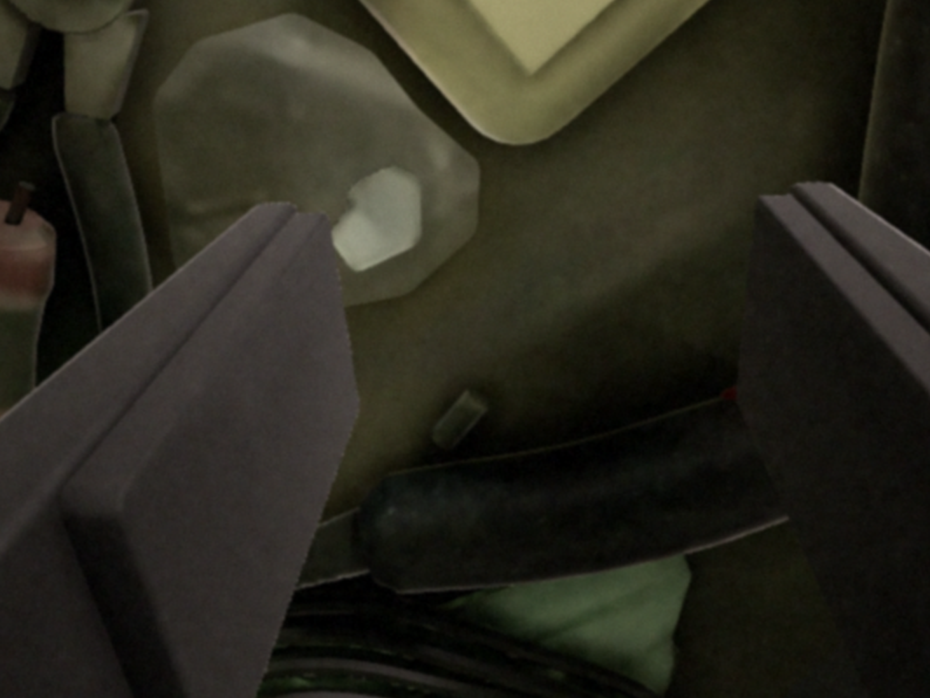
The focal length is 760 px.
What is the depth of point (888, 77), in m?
0.155
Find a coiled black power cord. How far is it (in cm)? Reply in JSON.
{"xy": [526, 690], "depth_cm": 24.9}
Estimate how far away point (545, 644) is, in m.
0.250
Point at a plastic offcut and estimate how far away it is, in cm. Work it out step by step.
Pixel: (456, 421)
Edge pixels: (437, 444), (481, 394)
Size in pixels = sqrt((481 - 437)**2 + (444 - 394)**2) = 67 px
Actual size ~ 1.9 cm
Distance from the camera = focal length * actual size / size in pixels = 760 * 1.9 / 67 = 21.6 cm
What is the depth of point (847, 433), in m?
0.050
